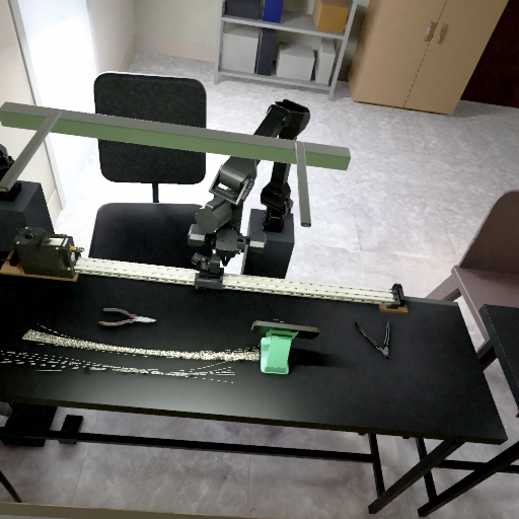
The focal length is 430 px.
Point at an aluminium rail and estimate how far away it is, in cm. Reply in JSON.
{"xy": [375, 296], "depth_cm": 117.7}
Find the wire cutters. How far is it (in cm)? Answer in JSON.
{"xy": [388, 338], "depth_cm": 111.1}
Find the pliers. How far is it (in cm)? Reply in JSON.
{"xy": [136, 317], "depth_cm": 104.8}
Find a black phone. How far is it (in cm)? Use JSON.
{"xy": [312, 334], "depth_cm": 94.8}
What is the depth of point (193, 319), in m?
1.078
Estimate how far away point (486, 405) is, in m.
1.024
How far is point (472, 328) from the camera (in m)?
2.229
